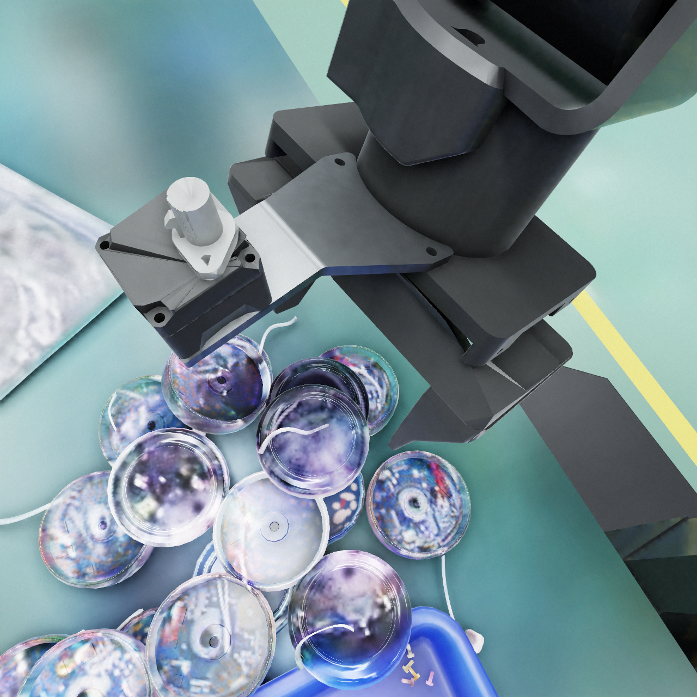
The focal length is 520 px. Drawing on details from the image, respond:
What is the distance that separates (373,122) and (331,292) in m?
0.26

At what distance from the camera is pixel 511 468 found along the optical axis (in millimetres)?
348

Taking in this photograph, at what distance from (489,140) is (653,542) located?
0.47 meters

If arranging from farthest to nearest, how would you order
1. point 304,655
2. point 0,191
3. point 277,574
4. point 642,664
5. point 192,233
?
point 0,191 > point 642,664 > point 277,574 > point 304,655 > point 192,233

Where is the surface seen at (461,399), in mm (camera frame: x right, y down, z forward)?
(32, 15, 150)

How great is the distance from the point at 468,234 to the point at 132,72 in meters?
0.47

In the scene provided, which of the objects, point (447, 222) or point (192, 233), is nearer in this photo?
point (192, 233)

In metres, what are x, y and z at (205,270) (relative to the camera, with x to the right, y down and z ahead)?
(-0.027, -0.015, 0.098)

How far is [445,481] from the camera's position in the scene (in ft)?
1.08

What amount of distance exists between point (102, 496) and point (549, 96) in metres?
0.31

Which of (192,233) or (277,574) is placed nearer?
(192,233)

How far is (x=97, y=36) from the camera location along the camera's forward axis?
0.50 m

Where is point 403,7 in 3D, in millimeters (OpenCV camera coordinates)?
(13, -78, 120)

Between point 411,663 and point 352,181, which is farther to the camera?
point 411,663

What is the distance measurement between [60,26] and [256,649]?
1.870 ft

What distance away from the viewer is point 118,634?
0.856 feet

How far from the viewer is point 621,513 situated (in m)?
0.82

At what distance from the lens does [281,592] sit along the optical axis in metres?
0.29

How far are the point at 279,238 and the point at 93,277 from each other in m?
0.29

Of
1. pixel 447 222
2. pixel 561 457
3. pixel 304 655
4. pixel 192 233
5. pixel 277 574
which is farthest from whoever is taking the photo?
pixel 561 457

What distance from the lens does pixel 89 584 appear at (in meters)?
0.28

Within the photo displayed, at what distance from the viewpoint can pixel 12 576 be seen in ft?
0.98

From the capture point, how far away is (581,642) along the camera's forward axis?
0.30 meters
